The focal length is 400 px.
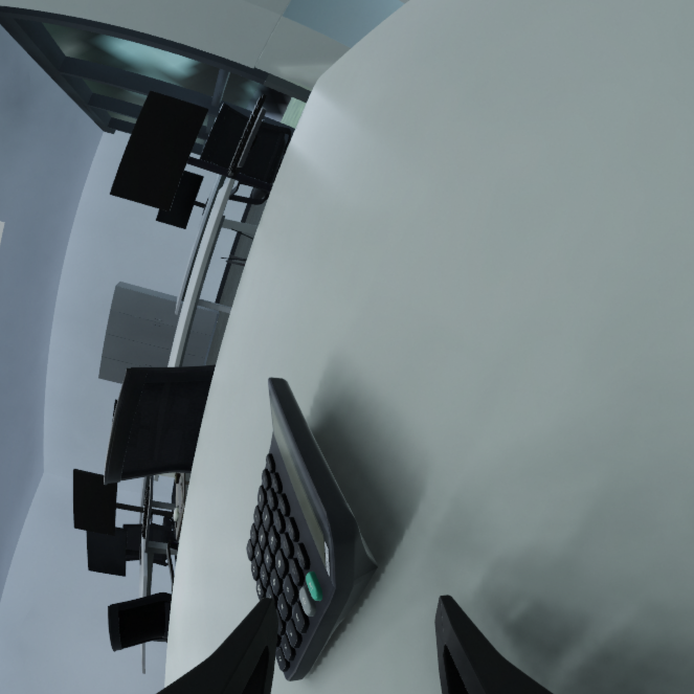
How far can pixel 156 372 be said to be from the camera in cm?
86.1

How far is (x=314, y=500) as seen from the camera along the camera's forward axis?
0.14 meters

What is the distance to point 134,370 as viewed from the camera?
0.82m

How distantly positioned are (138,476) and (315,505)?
1159mm

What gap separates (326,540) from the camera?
0.446 ft

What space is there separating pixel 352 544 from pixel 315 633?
0.07m

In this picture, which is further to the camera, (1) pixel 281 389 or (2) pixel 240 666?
(1) pixel 281 389

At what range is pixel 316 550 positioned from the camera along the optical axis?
16.0 centimetres

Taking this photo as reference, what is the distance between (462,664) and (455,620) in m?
0.01

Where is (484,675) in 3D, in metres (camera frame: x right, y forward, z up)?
(0.027, 0.058, -0.068)

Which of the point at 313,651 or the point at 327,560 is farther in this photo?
the point at 313,651

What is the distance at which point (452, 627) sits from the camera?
7.9cm

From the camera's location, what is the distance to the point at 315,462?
15.7 cm

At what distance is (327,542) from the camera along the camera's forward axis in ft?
0.44

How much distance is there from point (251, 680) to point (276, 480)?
136mm

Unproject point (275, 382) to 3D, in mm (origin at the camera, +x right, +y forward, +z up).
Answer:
(-39, 214, -20)

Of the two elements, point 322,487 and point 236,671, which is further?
point 322,487

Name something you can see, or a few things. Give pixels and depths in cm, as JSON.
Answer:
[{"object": "dark grey calculator", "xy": [313, 583], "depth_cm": 15.4}, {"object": "chair", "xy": [147, 605], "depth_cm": 143.2}]
